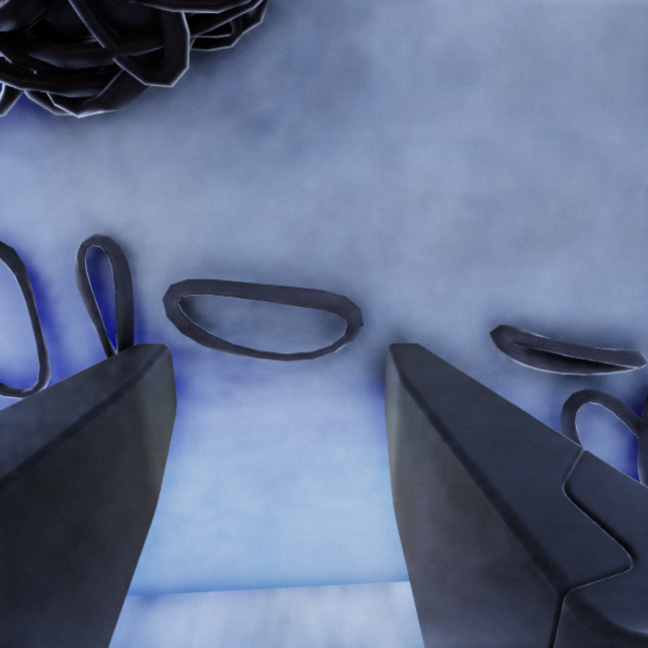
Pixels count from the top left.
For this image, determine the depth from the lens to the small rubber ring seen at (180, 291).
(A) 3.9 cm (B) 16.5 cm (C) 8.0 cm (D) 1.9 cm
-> C
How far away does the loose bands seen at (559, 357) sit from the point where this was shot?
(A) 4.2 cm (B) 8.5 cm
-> B
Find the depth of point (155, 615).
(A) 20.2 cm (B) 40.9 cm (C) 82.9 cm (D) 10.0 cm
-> D
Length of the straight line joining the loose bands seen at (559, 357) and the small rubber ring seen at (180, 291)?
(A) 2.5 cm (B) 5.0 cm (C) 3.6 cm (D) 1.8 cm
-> B
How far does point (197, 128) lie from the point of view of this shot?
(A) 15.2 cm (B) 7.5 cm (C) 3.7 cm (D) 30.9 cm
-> B
